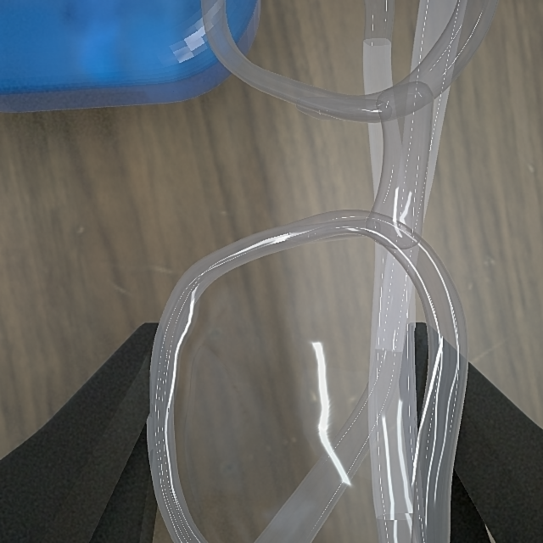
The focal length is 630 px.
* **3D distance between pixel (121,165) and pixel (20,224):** 3.9cm.
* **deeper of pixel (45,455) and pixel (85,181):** Pixel (85,181).
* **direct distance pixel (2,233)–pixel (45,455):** 16.2cm.
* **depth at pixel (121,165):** 20.9cm.
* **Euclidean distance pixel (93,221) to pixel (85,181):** 1.4cm.
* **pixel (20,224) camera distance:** 20.9cm.
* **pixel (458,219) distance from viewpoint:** 21.0cm.
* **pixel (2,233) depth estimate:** 20.9cm.
